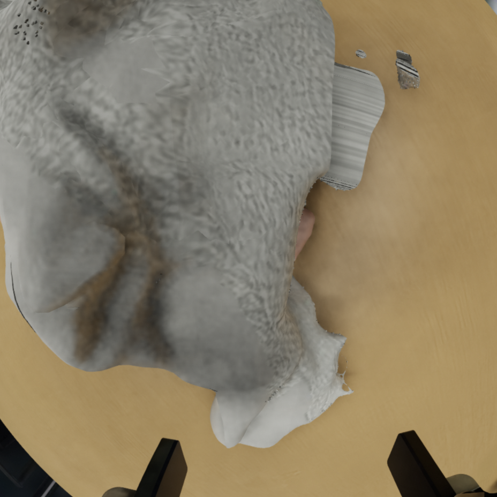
offset to the surface at (389, 310), gripper frame ... Right by 2.9 in, up by 1.2 in and forward by 3.0 in.
the surface at (393, 55) offset from gripper (L/R) ... Right by 3.3 in.
planar fingertip move to the surface at (383, 220) ... Right by 2.5 in and up by 3.6 in.
wrist cam up-down from the gripper's centerline to the surface at (393, 55) ... Up by 8.5 in.
the surface at (393, 55) forward distance from tips along the gripper's axis ... 3.0 in.
